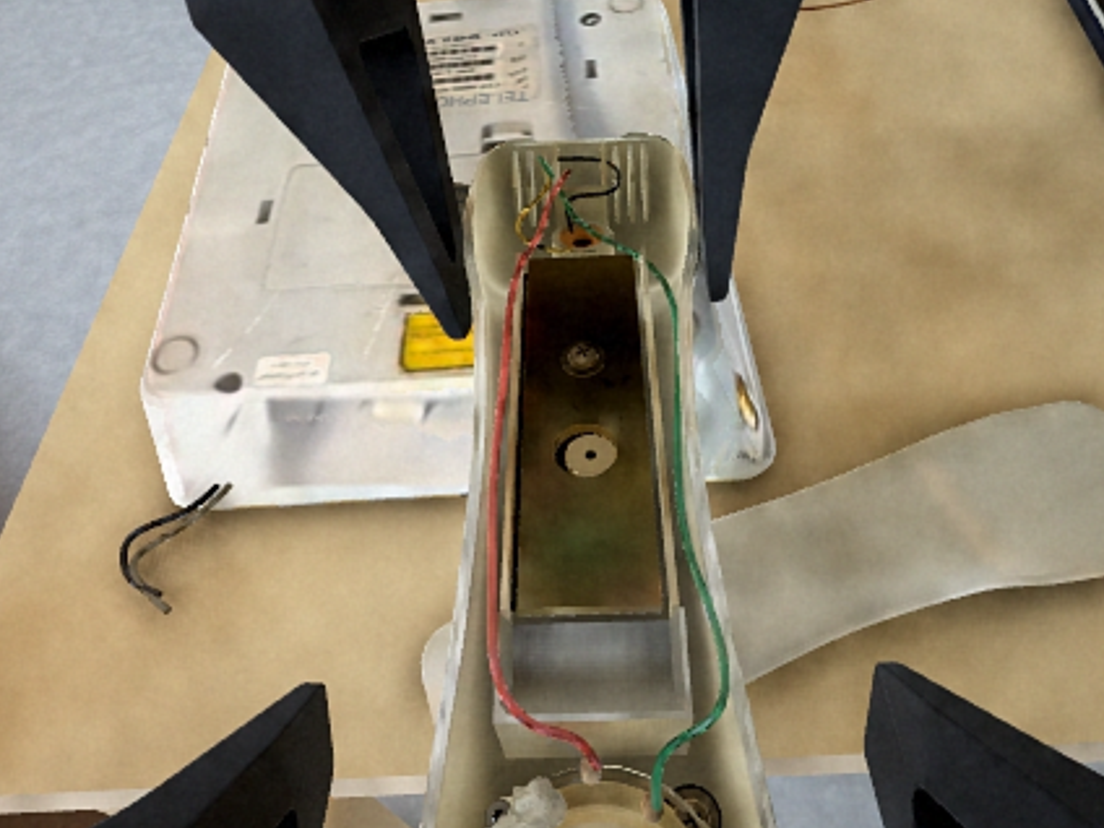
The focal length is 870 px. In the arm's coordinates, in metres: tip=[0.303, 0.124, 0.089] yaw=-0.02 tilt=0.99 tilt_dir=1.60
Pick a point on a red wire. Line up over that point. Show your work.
Red wire: pixel (506, 342)
Where the gripper would land: (607, 766)
Error right in the picture ≈ -0.015 m
Error up in the picture ≈ 0.066 m
Picture right, in the arm's axes = (cos(yaw), sin(yaw)) = (cos(-0.02), sin(-0.02)) = (1.000, -0.020)
Picture up, in the arm's axes = (-sin(yaw), cos(yaw)) = (0.020, 1.000)
Move = error right × picture right + error up × picture up = -0.015 × (1.000, -0.020) + 0.066 × (0.020, 1.000) = (-0.014, 0.066) m
Goal = tip + move = (0.303, 0.124) + (-0.014, 0.066) = (0.289, 0.190) m
Distance to move = √((-0.014)² + 0.066²) = 0.067 m
Lined up already (within 0.02 m)? 0.067 ≥ 0.02, so no
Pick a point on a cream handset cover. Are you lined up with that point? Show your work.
Cream handset cover: pixel (1008, 467)
Where the gripper would land: (607, 766)
Error right in the picture ≈ 0.104 m
Error up in the picture ≈ 0.082 m
Picture right, in the arm's axes = (cos(yaw), sin(yaw)) = (cos(-0.02), sin(-0.02)) = (1.000, -0.020)
Picture up, in the arm's axes = (-sin(yaw), cos(yaw)) = (0.020, 1.000)
Move = error right × picture right + error up × picture up = 0.104 × (1.000, -0.020) + 0.082 × (0.020, 1.000) = (0.106, 0.080) m
Goal = tip + move = (0.303, 0.124) + (0.106, 0.080) = (0.409, 0.204) m
Distance to move = √(0.106² + 0.080²) = 0.133 m
Lined up (within 0.02 m)? 0.133 ≥ 0.02, so no
